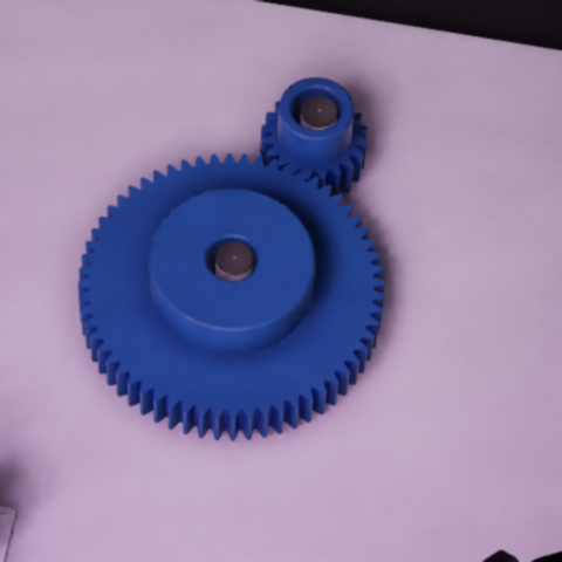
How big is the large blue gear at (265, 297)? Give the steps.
Physical size ≈ 6.2 cm
Edge pixels: (78, 297), (383, 297)
Size in the image = 383 − 78 = 305 px
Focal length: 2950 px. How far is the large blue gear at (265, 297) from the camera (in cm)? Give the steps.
Depth = focal length × physical size / size in the image = 2950 × 6.2 / 305 = 60.0 cm
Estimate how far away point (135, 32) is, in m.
0.645
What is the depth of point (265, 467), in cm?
59.3
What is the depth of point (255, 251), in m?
0.594
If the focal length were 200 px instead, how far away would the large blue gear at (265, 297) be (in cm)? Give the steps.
Depth = focal length × physical size / size in the image = 200 × 6.2 / 305 = 4.1 cm
